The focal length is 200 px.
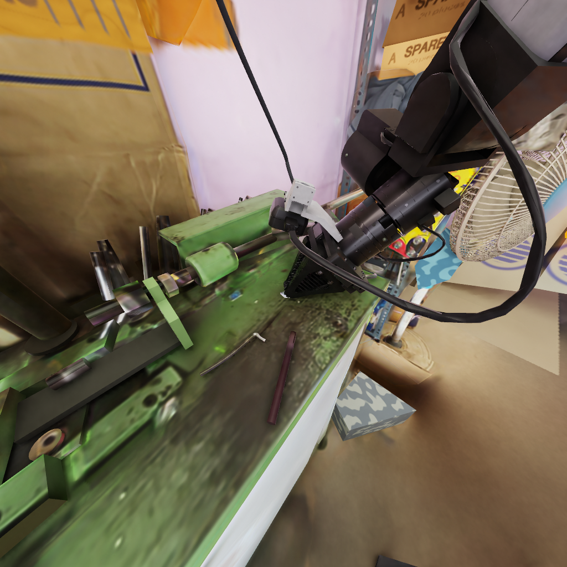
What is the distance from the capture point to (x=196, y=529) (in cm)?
12.9

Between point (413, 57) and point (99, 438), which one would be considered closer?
point (99, 438)

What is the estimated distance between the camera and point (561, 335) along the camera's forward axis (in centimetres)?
109.1

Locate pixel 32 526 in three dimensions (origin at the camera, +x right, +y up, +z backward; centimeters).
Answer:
(-15.9, -15.4, -12.6)

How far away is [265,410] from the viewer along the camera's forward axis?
0.18 metres

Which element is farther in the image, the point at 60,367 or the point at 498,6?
the point at 60,367

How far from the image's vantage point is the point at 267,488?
249 millimetres

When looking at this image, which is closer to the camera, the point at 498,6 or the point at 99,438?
the point at 498,6

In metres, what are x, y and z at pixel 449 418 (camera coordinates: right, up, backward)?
(0.680, -0.553, -0.812)

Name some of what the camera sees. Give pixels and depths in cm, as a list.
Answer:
- white electric fan [497,192]: 46.5 cm
- black cable [254,84]: 21.3 cm
- brown cardboard sheet [159,14]: 24.2 cm
- dark grey pipe [60,332]: 23.7 cm
- washer [43,443]: 15.6 cm

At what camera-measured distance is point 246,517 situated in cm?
22.2

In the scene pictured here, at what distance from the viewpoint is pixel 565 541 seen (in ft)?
1.88

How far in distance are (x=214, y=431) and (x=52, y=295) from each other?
0.877ft

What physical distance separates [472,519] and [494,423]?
1.176 ft

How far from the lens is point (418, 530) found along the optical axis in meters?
0.60

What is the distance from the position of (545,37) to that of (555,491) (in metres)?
1.23

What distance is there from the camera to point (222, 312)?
26.9cm

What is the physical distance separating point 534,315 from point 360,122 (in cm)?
178.0
